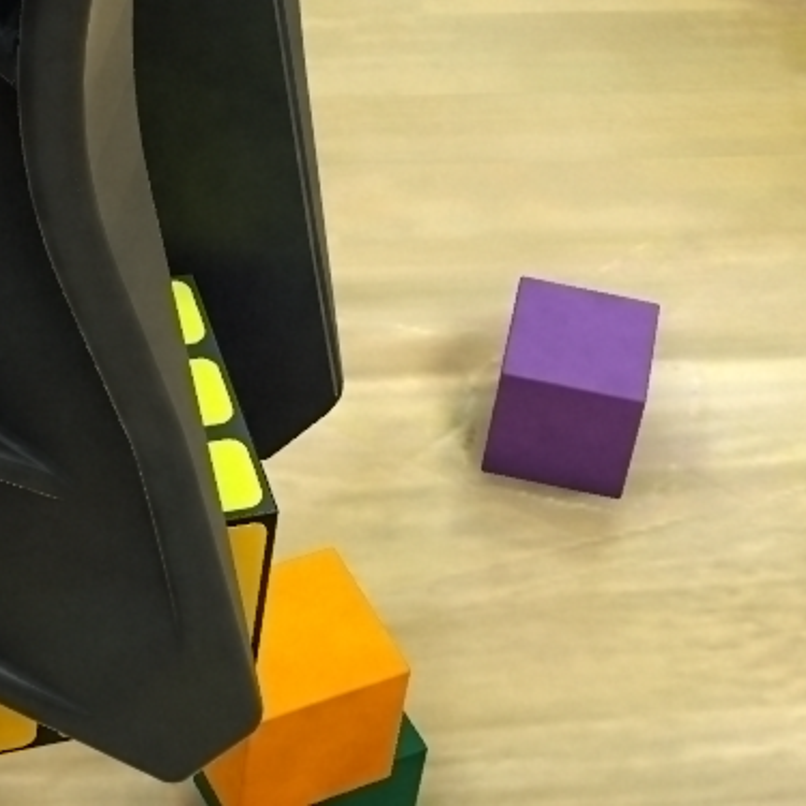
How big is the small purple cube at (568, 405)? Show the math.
Physical size ≈ 3.5 cm
Edge pixels: (552, 485), (592, 290)
Size in pixels = √((592 - 552)² + (485 - 290)²) = 199 px
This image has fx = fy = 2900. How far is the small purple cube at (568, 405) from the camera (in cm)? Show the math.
Depth = focal length · physical size / size in pixels = 2900 · 3.5 / 199 = 51.0 cm
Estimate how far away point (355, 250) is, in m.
0.555
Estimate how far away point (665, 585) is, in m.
0.506
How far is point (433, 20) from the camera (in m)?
0.610
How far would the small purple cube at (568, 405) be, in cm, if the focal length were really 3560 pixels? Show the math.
Depth = focal length · physical size / size in pixels = 3560 · 3.5 / 199 = 62.6 cm
